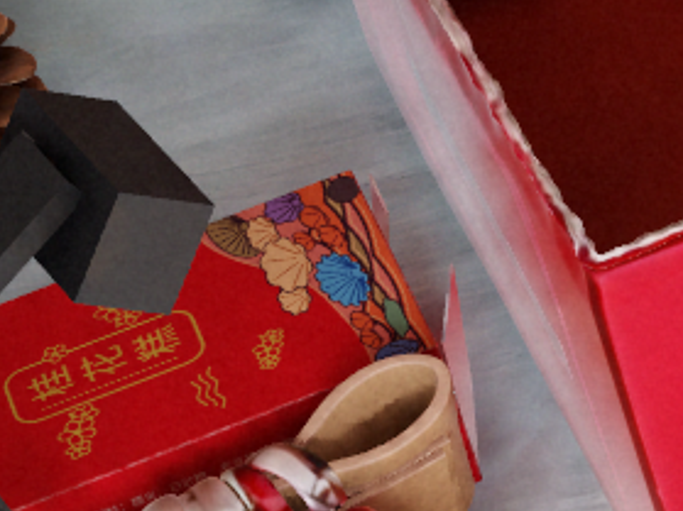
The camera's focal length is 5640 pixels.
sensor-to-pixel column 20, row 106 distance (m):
1.1
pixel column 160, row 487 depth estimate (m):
1.2
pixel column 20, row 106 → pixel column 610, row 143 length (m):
0.3
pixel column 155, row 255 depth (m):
1.1
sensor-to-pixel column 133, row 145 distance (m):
1.1
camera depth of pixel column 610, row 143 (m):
1.3
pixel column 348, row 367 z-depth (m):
1.2
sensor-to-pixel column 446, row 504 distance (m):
1.2
